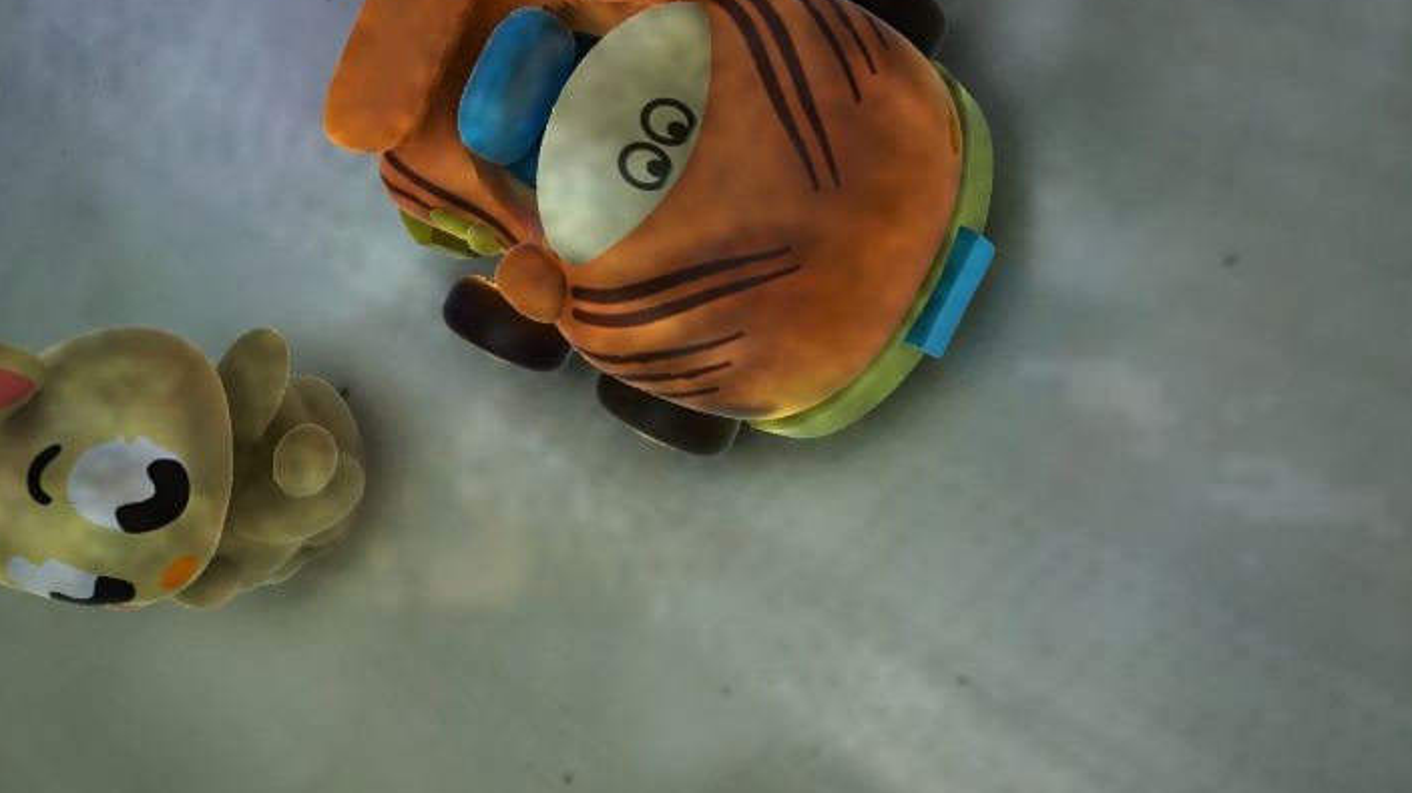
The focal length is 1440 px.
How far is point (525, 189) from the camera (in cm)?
28.5
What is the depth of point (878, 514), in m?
0.282
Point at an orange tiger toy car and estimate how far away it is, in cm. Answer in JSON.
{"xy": [635, 175], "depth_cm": 24.5}
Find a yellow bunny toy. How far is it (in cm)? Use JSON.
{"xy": [151, 476], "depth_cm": 26.7}
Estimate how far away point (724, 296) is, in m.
0.244
